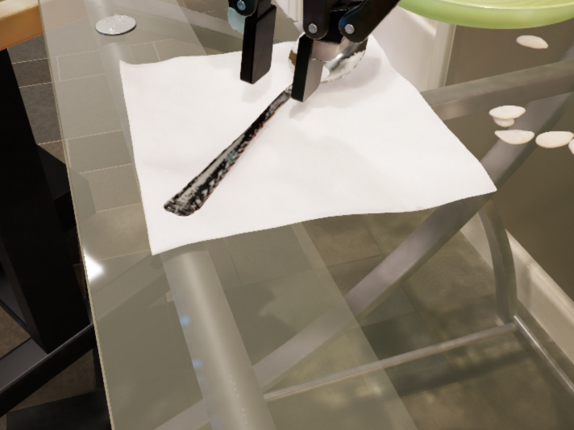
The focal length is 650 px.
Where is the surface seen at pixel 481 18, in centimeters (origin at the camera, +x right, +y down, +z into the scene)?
(12.7, -12.9, 43.1)

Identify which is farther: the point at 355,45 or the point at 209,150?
the point at 355,45

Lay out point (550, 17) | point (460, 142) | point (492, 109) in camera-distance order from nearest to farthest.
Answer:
1. point (460, 142)
2. point (492, 109)
3. point (550, 17)

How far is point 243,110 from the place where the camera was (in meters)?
0.359

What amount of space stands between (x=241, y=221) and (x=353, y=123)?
0.100m

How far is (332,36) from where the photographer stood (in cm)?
30.5

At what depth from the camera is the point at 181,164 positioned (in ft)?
1.085

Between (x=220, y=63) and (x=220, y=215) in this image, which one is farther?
(x=220, y=63)

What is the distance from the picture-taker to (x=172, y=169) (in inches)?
12.76

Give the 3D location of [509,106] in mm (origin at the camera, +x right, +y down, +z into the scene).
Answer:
(122, -60, 364)

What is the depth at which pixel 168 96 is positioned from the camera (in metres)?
0.372

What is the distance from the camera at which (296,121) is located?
1.166ft

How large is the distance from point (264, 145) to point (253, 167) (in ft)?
0.059

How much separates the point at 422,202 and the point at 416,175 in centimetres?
1.9

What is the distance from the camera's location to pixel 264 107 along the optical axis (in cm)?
36.4

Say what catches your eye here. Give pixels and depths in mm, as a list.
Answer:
- silver spoon (182,204): 302 mm

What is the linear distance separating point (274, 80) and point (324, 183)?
0.100m

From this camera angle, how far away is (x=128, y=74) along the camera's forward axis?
0.389 metres
